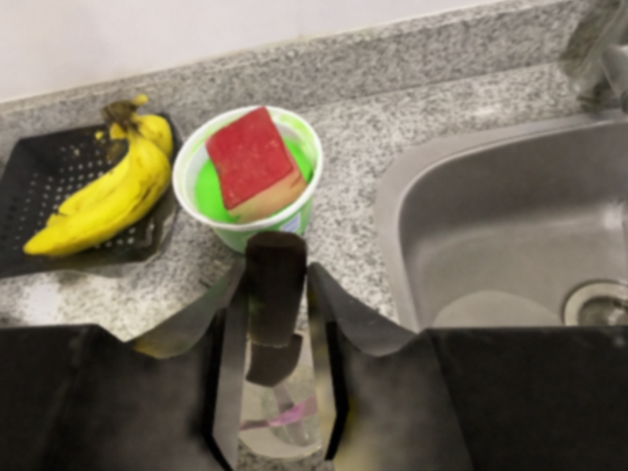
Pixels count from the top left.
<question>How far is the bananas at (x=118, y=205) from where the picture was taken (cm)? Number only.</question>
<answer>40.4</answer>
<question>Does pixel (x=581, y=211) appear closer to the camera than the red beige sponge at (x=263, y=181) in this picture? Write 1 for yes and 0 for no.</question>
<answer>0</answer>
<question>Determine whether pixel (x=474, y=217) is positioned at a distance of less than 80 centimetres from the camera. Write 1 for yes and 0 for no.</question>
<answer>1</answer>
